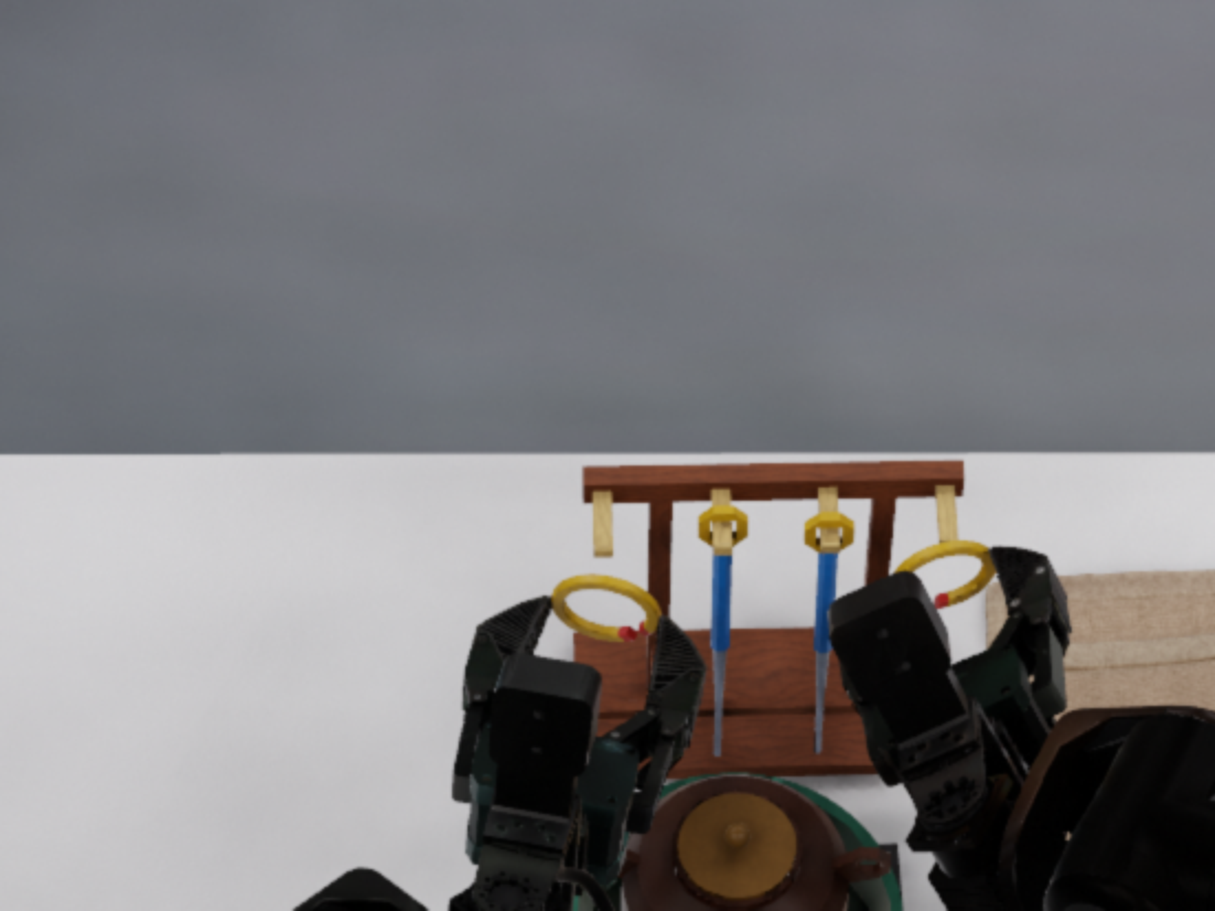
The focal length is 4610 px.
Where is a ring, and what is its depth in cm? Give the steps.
Location: (572, 618)
Endpoints: (551, 598), (659, 616)
Size in pixels = √((659 − 551)² + (616 − 598)²) = 109 px
Physical size ≈ 5.6 cm
Distance = focal length × physical size / size in pixels = 4610 × 5.6 / 109 = 236.8 cm
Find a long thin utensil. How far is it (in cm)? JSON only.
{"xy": [828, 570], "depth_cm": 242.8}
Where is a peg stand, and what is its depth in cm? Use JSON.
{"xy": [678, 479], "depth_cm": 241.2}
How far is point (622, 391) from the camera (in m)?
3.680
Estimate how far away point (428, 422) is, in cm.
364.9
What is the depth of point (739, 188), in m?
3.812
